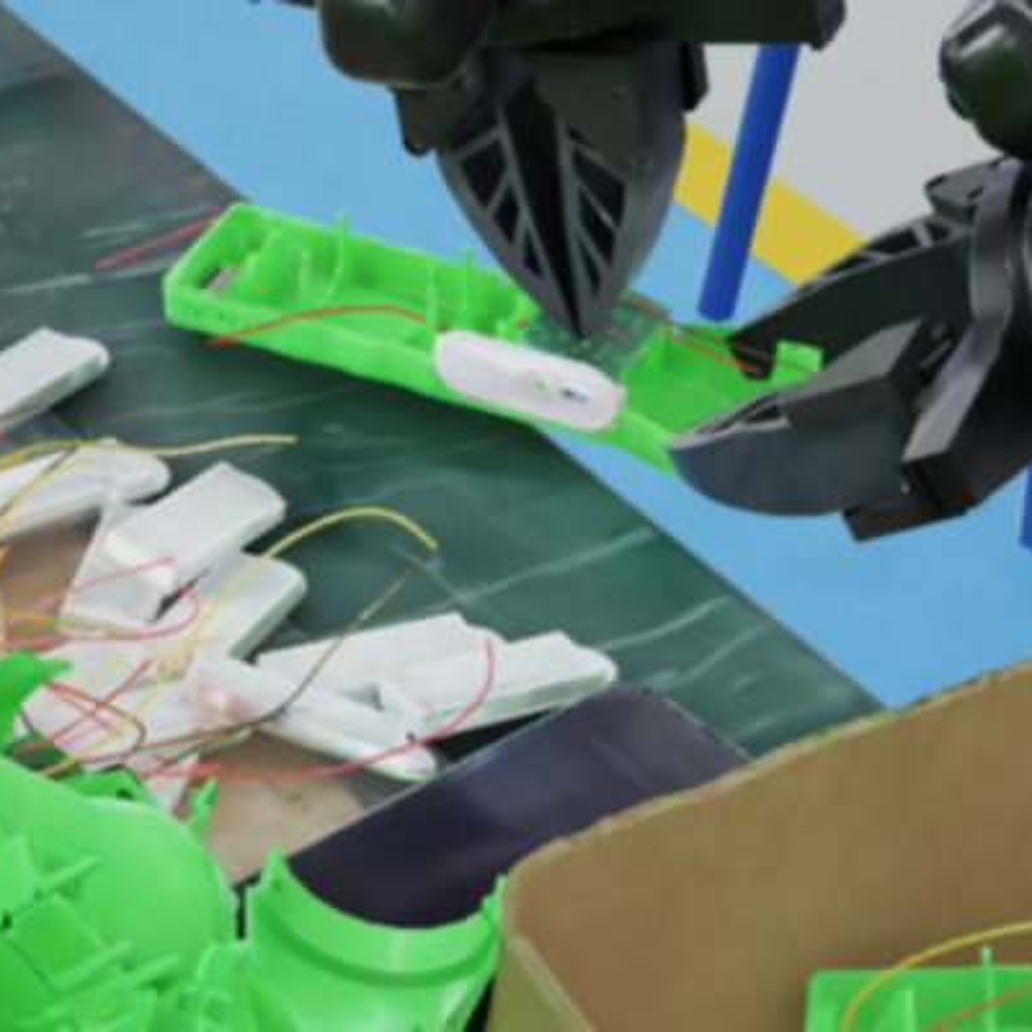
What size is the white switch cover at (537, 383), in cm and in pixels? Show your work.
True size ≈ 5.0 cm
Edge pixels: (433, 354), (619, 407)
Size in pixels = √((619 − 433)² + (407 − 354)²) = 193 px
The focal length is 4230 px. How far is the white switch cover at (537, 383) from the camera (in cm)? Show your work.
Distance from the camera = focal length × true size / size in pixels = 4230 × 5.0 / 193 = 109.6 cm
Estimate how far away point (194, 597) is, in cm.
97.7
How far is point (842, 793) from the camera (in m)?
0.85
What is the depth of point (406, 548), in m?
1.02
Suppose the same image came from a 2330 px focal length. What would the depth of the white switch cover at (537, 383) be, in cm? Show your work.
Distance from the camera = focal length × true size / size in pixels = 2330 × 5.0 / 193 = 60.4 cm
